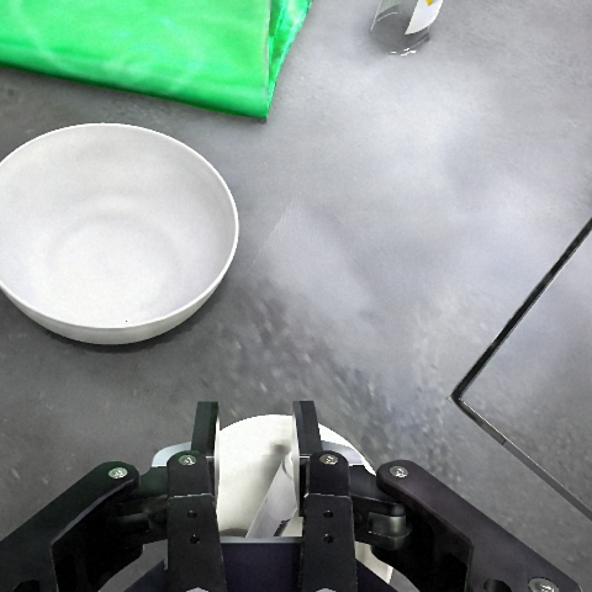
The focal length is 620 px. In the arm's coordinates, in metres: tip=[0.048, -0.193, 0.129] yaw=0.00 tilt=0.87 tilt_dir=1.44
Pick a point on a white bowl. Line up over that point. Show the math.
White bowl: pixel (84, 265)
Spot straight below the gripper: (220, 494)
Error right in the image ≈ -0.096 m
Error up in the image ≈ 0.182 m
Image right, in the arm's axes = (cos(yaw), sin(yaw)) = (cos(0.00), sin(0.00)) = (1.000, 0.000)
Image up, in the arm's axes = (-sin(yaw), cos(yaw)) = (0.000, 1.000)
Move = error right × image right + error up × image up = -0.096 × (1.000, 0.000) + 0.182 × (0.000, 1.000) = (-0.096, 0.182) m
Goal = tip + move = (0.048, -0.193) + (-0.096, 0.182) = (-0.048, -0.011) m
Length of the move = √((-0.096)² + 0.182²) = 0.206 m
Lined up before the move (within 0.02 m)? 0.206 ≥ 0.02, so no
